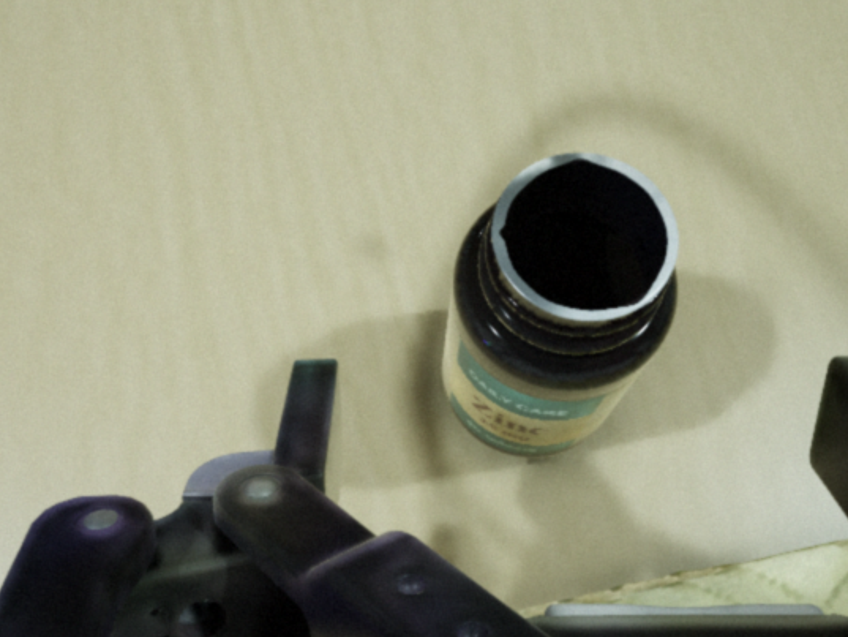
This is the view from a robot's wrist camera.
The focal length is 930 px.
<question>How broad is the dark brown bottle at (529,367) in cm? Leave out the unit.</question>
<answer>4.6</answer>
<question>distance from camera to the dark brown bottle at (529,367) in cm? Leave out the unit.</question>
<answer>18.5</answer>
